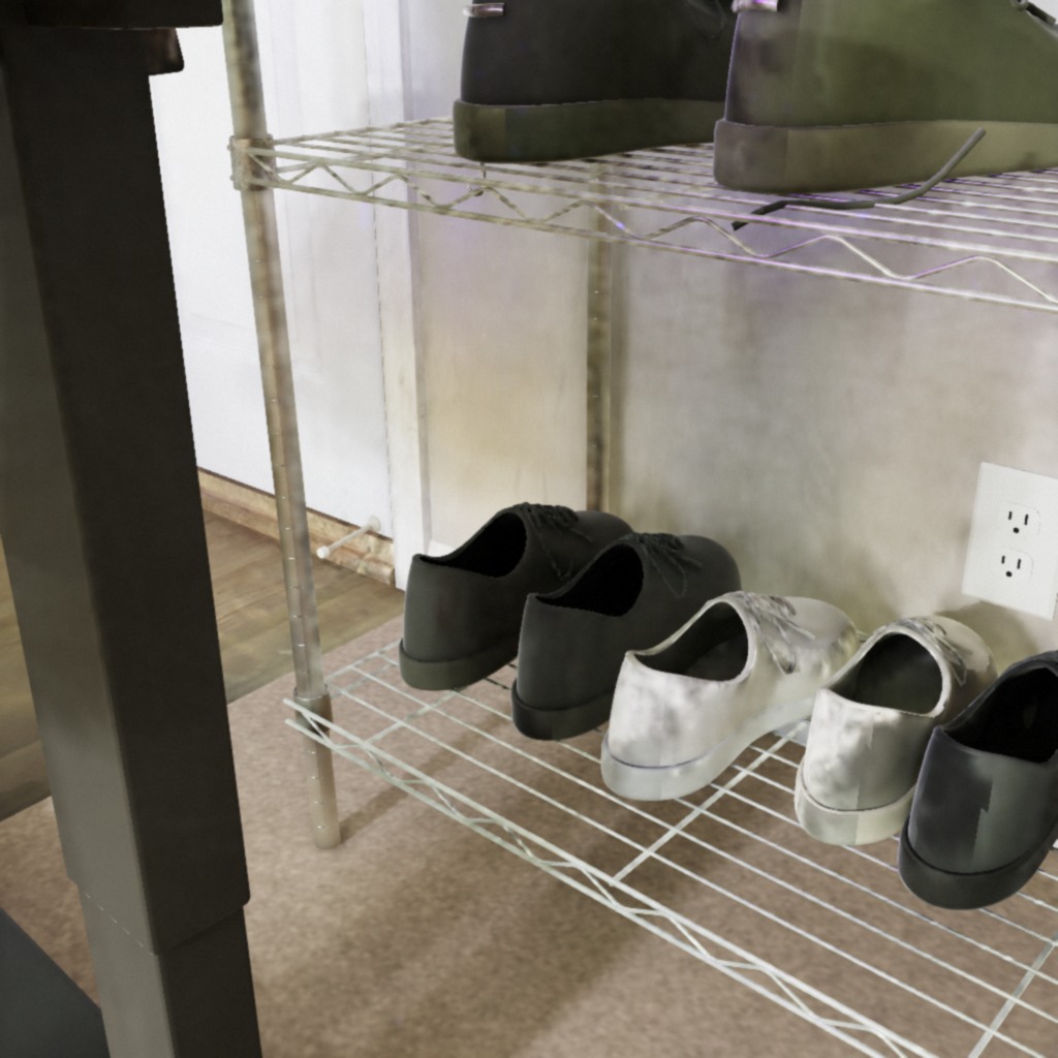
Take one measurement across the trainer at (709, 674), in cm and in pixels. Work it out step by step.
Physical size ≈ 10.0 cm
Opposite edges: (679, 629), (754, 740)
Apparent size = √((754 - 679)² + (740 - 629)²) = 134 px
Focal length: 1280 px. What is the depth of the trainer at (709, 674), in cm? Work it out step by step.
Depth = focal length × physical size / apparent size = 1280 × 10.0 / 134 = 95.5 cm
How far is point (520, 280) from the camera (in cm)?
127.9
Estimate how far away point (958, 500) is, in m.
1.050
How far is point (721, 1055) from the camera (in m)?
0.881
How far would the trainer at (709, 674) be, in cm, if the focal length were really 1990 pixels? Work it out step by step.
Depth = focal length × physical size / apparent size = 1990 × 10.0 / 134 = 148.5 cm
